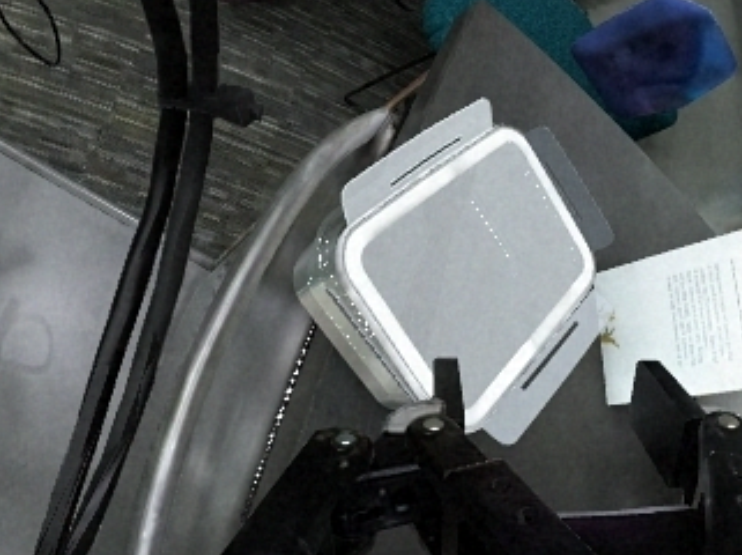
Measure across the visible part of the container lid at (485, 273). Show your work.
Actual size ≈ 16.2 cm
Edges: (393, 150), (563, 378)
Size in the image = √((563 - 393)² + (378 - 150)²) = 284 px
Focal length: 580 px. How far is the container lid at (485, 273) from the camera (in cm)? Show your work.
Depth = focal length × actual size / size in the image = 580 × 16.2 / 284 = 33.1 cm
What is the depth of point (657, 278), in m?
0.441
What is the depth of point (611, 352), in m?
0.477
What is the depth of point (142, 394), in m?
0.093
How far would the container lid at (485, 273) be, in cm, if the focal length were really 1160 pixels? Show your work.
Depth = focal length × actual size / size in the image = 1160 × 16.2 / 284 = 66.2 cm
